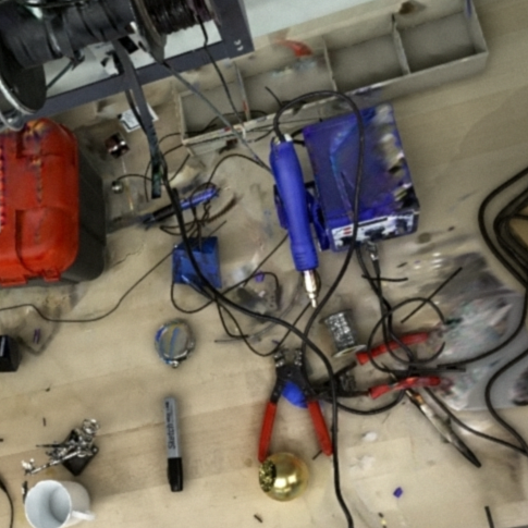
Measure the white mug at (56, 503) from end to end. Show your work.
Actual span ≈ 10.1 cm
Edges: (25, 512), (88, 494)
Span in pixels = sqrt((88 - 25)^2 + (512 - 494)^2) = 66 px
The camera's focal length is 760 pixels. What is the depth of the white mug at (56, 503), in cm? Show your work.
Depth = focal length * actual span / span in pixels = 760 * 10.1 / 66 = 116.3 cm
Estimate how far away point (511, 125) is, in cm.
110.3
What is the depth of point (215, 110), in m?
0.973
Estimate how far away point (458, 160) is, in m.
1.114
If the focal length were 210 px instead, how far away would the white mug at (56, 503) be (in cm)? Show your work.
Depth = focal length * actual span / span in pixels = 210 * 10.1 / 66 = 32.1 cm
